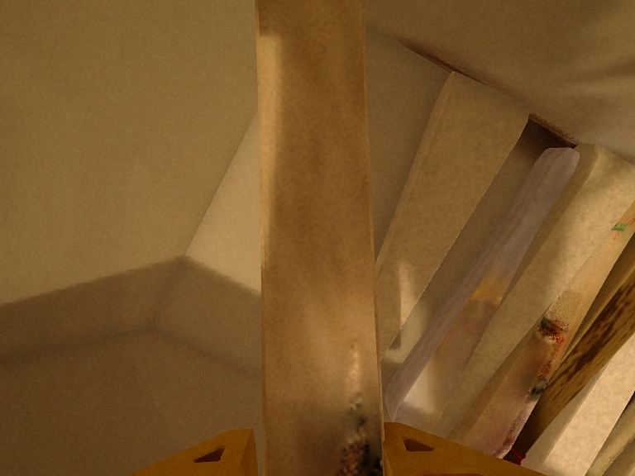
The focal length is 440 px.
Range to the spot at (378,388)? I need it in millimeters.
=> 77 mm
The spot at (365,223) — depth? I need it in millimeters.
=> 76 mm
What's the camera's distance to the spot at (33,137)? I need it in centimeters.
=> 13.9 cm
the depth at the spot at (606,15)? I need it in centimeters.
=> 10.4 cm
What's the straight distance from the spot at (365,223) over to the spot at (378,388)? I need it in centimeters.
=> 2.9 cm
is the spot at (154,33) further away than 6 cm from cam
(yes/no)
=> Yes
